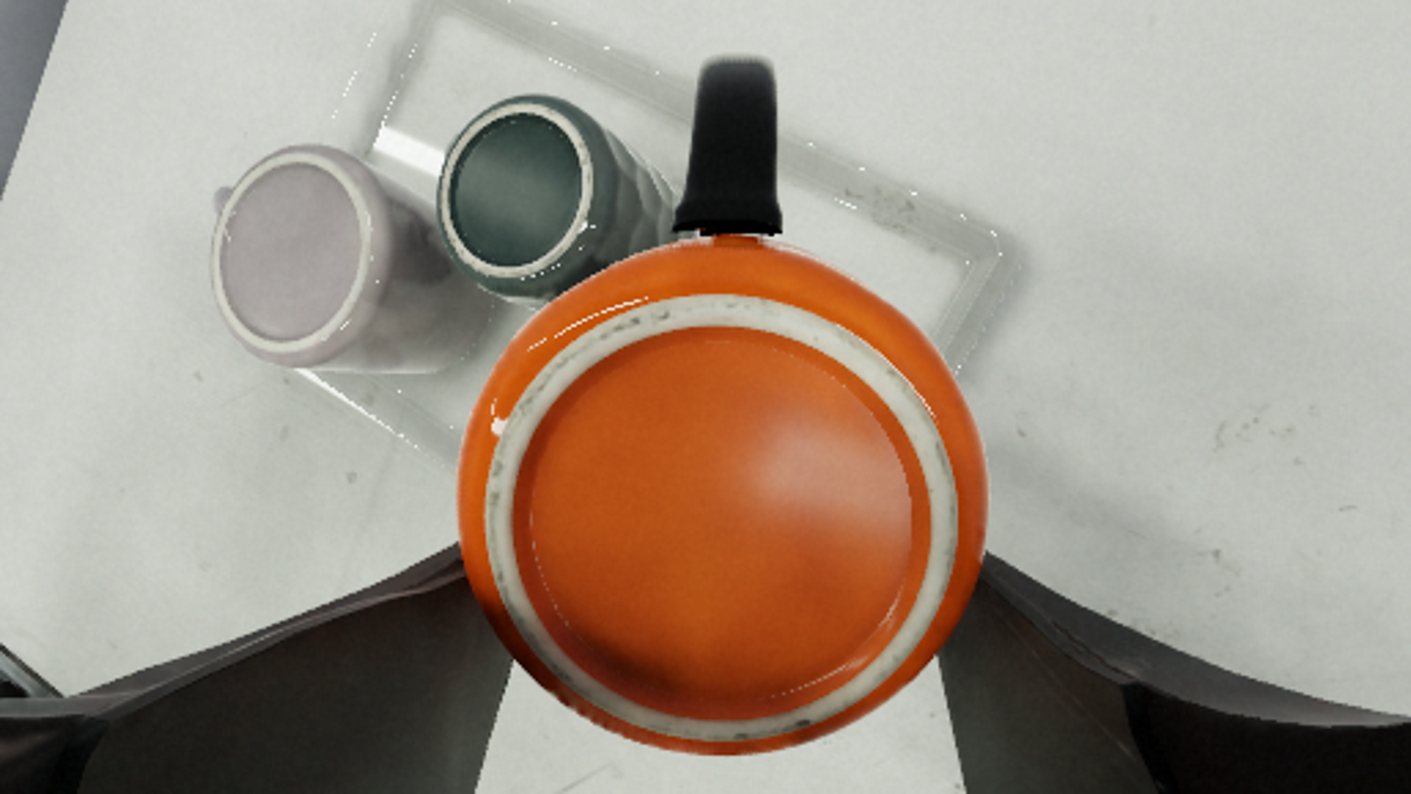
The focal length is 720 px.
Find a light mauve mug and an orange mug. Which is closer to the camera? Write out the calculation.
Light mauve mug: at (352, 243), depth ≈ 32.0 cm
Orange mug: at (709, 465), depth ≈ 10.7 cm
Compare the depths: 10.7 < 32.0
Closer: orange mug
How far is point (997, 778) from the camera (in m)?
0.113
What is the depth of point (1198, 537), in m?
0.306
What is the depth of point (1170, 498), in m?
0.309
